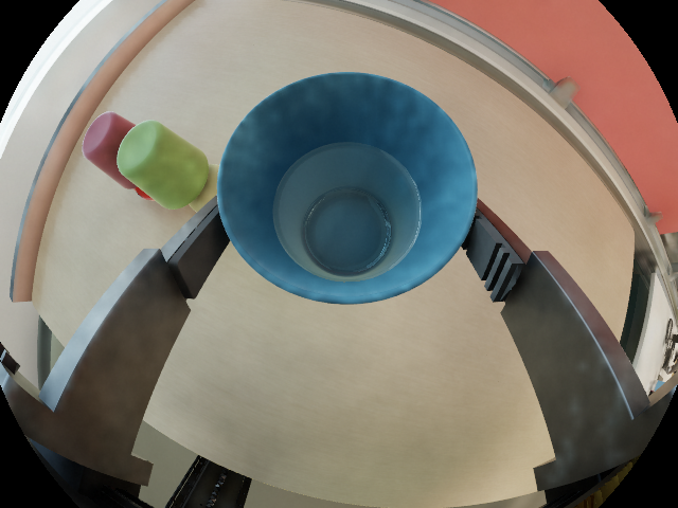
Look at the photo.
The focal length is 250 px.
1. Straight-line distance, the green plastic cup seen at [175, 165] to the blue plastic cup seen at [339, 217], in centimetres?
~17.8 centimetres
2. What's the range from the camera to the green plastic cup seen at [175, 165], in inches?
Approximately 7.1 inches.
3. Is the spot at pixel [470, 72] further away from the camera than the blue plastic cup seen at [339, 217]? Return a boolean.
True
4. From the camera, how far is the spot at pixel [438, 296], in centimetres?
Looks like 33.1 centimetres.
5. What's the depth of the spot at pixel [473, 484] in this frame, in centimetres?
Close to 31.4 centimetres.
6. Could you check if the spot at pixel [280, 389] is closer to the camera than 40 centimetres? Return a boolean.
True
